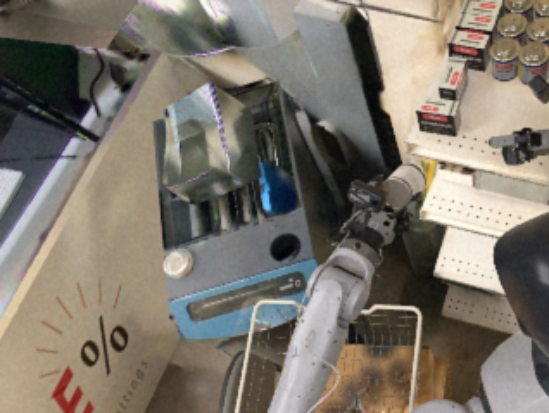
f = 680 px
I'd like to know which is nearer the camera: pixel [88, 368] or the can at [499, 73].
the can at [499, 73]
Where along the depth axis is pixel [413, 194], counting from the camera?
130 centimetres
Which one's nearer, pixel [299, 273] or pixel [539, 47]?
pixel [539, 47]
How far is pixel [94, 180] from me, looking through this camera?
228 centimetres
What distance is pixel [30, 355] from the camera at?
217 centimetres
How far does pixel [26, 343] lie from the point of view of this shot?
215 centimetres
